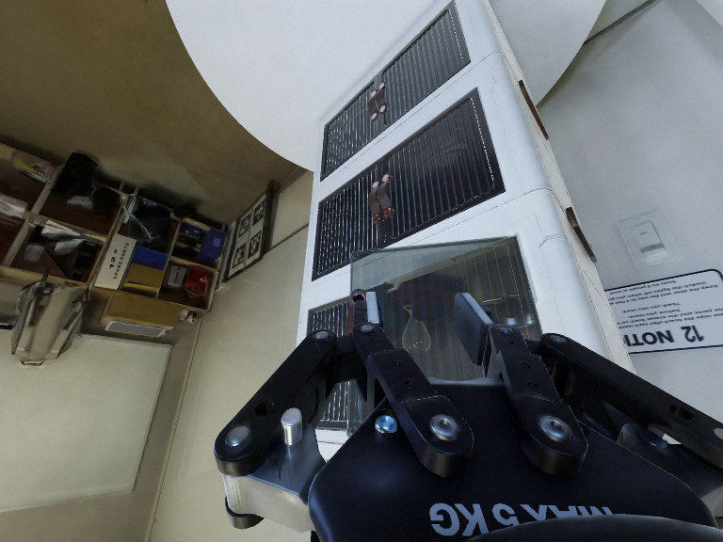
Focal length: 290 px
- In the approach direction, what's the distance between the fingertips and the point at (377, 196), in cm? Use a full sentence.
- The forward distance from the fingertips along the approach axis to the point at (377, 196) is 37.3 centimetres.
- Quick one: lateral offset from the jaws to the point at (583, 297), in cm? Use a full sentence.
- The lateral shift required before the jaws line up with the point at (583, 297) is 17.7 centimetres to the right.
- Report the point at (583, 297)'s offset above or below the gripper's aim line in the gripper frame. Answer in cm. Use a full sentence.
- The TCP, moving up or down in gripper coordinates to center on the point at (583, 297), needs to go 3.7 centimetres down.
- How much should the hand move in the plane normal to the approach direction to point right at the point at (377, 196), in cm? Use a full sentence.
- The sideways and vertical offset from the gripper's axis to the point at (377, 196) is 0.8 centimetres to the right and 3.0 centimetres up.
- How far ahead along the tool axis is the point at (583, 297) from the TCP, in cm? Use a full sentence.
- Projected onto the approach axis, the distance from the fingertips to the point at (583, 297) comes to 9.0 centimetres.
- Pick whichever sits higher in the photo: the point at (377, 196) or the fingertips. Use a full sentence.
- In the photo, the point at (377, 196) appears higher than the fingertips.
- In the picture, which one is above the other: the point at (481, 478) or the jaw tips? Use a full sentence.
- The jaw tips appear above the point at (481, 478) in the picture.
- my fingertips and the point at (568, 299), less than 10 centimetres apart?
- No
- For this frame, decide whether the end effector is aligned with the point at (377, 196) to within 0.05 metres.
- Yes
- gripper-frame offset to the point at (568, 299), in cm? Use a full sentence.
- In the end effector's frame, the offset from the fingertips to the point at (568, 299) is 16.5 centimetres to the right, 3.9 centimetres down and 9.2 centimetres forward.
